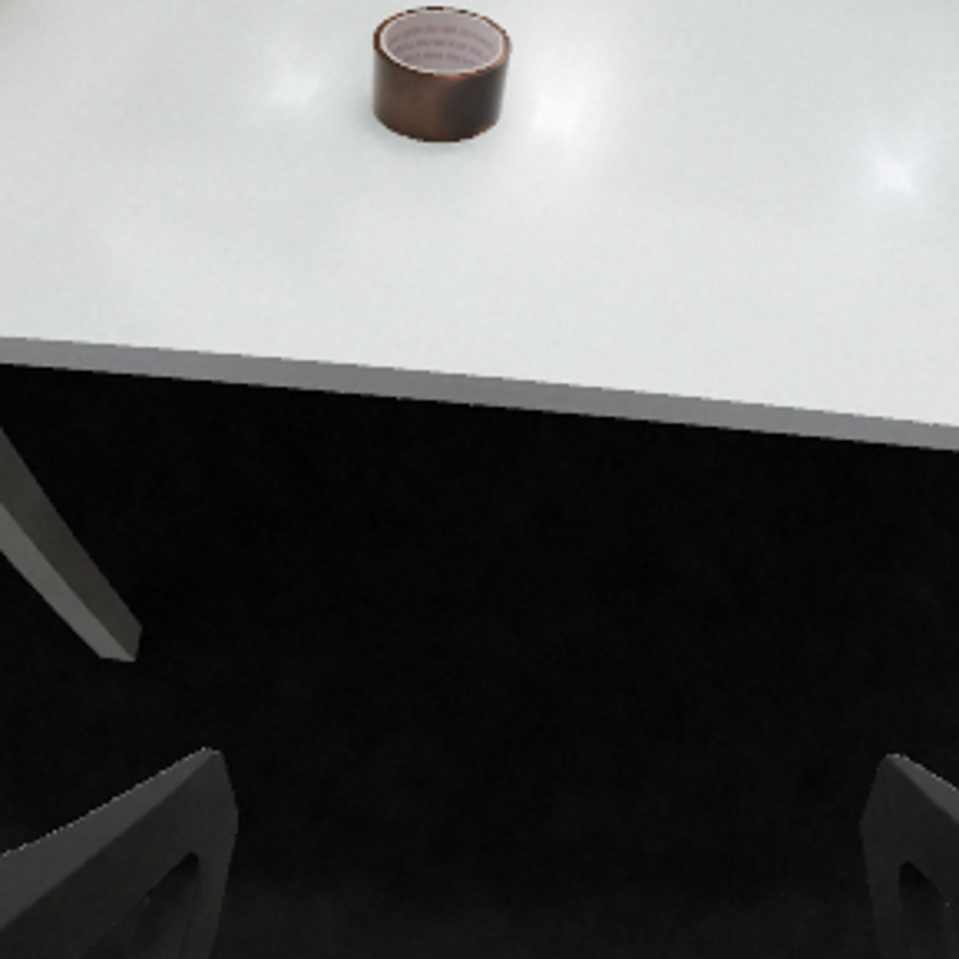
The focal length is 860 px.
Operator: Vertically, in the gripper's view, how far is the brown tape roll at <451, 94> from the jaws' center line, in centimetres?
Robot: Up 10.1 centimetres.
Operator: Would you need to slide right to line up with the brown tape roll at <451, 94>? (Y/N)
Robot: N.
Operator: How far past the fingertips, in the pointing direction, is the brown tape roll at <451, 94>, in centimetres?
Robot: 42.9 centimetres.
